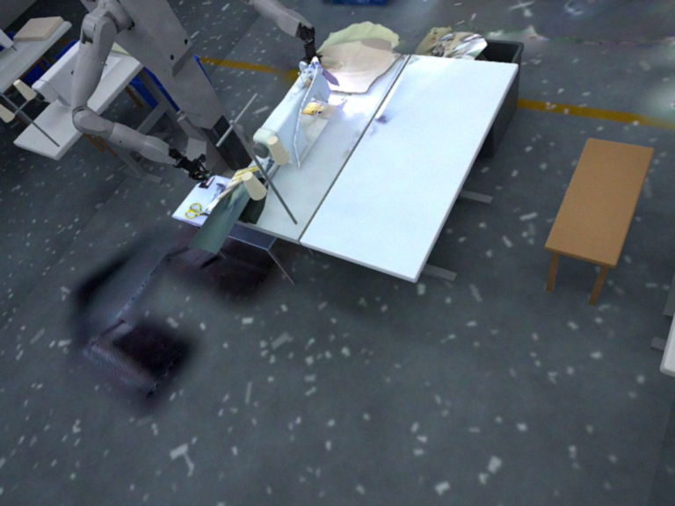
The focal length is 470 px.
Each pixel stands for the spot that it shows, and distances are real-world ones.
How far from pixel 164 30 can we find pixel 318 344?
1.79 metres

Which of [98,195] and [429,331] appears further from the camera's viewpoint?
[98,195]

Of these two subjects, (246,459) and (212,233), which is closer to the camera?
(212,233)

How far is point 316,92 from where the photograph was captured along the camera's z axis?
2328mm

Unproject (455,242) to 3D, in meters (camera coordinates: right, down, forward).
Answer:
(0.677, -0.058, 2.700)

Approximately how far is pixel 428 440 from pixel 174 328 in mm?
1685

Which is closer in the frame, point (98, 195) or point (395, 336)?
point (395, 336)

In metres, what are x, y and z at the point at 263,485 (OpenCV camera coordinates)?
(-0.365, 1.141, 2.314)

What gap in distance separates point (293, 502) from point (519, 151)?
233.8 centimetres

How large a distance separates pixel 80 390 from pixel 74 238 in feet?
4.32

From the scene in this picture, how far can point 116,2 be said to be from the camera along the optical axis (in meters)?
2.14

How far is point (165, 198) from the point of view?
3.62 meters

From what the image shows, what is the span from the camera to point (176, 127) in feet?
13.11

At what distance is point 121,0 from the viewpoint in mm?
2117

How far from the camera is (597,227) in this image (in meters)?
2.00

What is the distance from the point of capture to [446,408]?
7.392 ft

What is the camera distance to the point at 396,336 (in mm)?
2513
